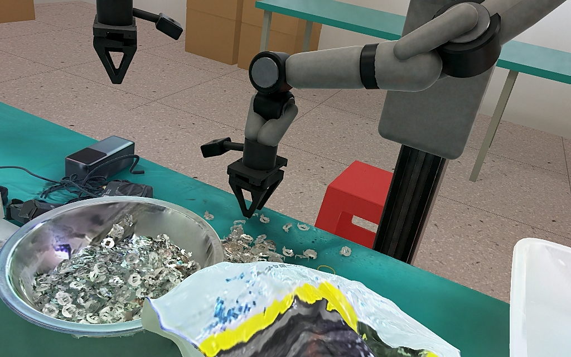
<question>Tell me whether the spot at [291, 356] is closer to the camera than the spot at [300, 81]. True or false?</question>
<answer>True</answer>
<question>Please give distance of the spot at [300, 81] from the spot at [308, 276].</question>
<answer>30.0 centimeters</answer>
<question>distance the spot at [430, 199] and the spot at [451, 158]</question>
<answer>20.2 centimeters</answer>
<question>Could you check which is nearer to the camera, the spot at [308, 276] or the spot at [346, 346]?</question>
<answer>The spot at [346, 346]</answer>
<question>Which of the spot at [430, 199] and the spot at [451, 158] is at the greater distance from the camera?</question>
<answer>The spot at [430, 199]</answer>
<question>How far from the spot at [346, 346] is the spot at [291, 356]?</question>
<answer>5.5 centimeters</answer>
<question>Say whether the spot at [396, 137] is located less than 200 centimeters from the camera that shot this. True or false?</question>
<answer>True</answer>
